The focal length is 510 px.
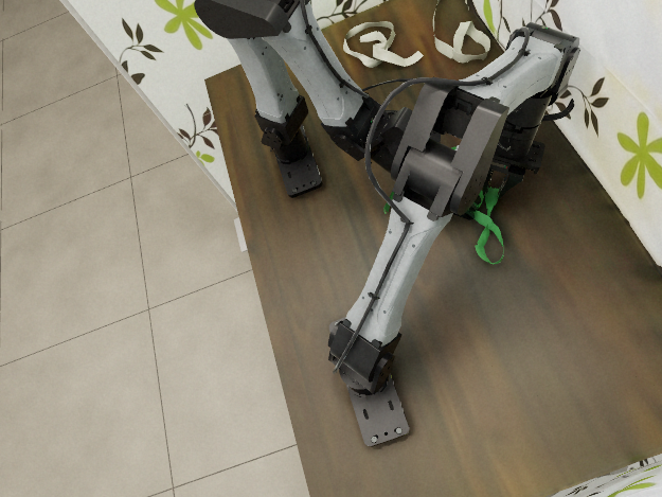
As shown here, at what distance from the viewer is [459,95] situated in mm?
546

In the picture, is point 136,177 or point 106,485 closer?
point 106,485

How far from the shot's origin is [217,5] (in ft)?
2.025

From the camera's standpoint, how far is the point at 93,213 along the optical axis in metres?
2.050

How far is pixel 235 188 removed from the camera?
1.009 meters

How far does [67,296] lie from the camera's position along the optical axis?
6.282ft

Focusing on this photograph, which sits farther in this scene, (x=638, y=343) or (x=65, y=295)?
(x=65, y=295)

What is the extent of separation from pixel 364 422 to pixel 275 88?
1.717ft

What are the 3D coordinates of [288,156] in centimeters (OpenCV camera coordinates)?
(-8.0, -17.4, 96.4)

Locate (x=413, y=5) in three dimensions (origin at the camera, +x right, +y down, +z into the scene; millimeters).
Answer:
(178, -522, 1098)

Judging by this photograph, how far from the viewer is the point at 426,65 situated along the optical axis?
102.4 cm

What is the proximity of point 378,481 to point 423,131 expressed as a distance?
19.65 inches

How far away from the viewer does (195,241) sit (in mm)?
1883

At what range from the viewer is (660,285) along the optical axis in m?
0.755

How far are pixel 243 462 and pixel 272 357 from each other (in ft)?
1.046

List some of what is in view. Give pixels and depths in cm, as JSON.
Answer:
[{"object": "green ribbon", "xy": [490, 193], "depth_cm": 87.3}, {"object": "white ribbon", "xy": [461, 30], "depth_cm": 100.9}]

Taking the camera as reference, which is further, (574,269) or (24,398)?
(24,398)

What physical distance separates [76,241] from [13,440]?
0.739 metres
